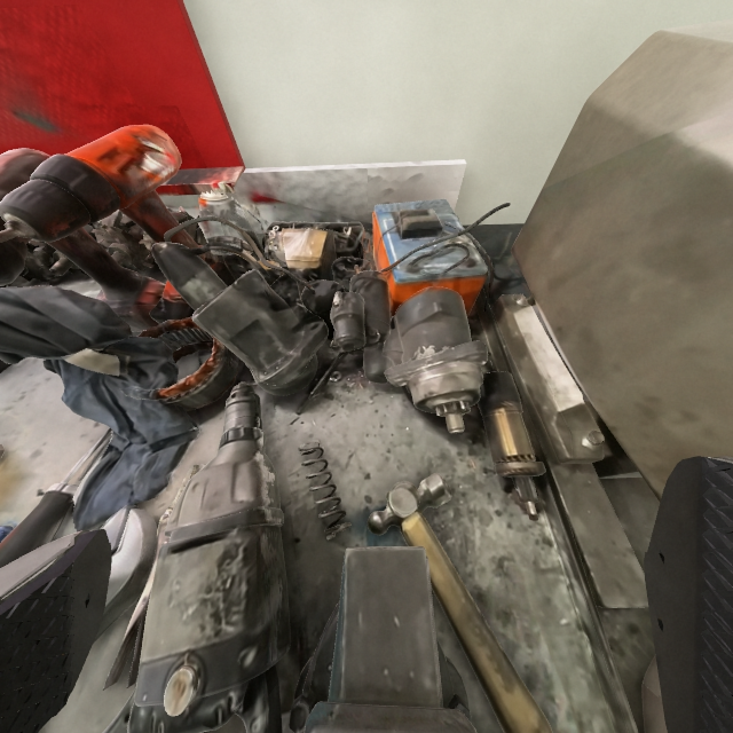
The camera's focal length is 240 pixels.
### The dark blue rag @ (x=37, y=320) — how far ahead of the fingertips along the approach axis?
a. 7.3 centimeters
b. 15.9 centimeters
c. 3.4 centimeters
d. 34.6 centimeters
b

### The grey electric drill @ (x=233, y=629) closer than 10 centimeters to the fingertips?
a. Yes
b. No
b

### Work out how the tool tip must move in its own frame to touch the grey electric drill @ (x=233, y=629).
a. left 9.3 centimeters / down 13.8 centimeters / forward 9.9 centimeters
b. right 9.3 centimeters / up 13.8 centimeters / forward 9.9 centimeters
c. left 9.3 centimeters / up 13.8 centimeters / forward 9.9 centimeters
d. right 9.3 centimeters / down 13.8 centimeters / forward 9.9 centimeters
a

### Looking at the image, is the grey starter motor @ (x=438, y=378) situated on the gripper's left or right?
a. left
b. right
b

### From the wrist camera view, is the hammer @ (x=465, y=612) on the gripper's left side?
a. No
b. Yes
a

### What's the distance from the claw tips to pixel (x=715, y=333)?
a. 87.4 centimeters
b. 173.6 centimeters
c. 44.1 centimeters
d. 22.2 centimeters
d

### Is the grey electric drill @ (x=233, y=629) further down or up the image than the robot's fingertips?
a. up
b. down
b

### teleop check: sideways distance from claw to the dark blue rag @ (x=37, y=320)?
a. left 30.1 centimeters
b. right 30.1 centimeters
a

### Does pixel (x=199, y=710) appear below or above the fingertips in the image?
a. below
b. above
a

